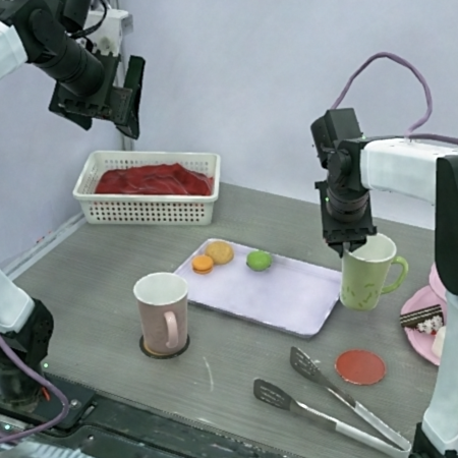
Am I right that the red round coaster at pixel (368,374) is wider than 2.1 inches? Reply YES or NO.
YES.
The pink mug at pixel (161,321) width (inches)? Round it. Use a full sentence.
The true width of the pink mug at pixel (161,321) is 3 inches.
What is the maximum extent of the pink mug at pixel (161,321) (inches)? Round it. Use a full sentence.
The estimated length of the pink mug at pixel (161,321) is 5 inches.
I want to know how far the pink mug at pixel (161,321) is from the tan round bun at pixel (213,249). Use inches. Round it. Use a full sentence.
The straight-line distance between the pink mug at pixel (161,321) and the tan round bun at pixel (213,249) is 11 inches.
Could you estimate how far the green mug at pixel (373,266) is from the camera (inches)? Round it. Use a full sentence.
From the viewpoint of this photo, the green mug at pixel (373,266) is 39 inches away.
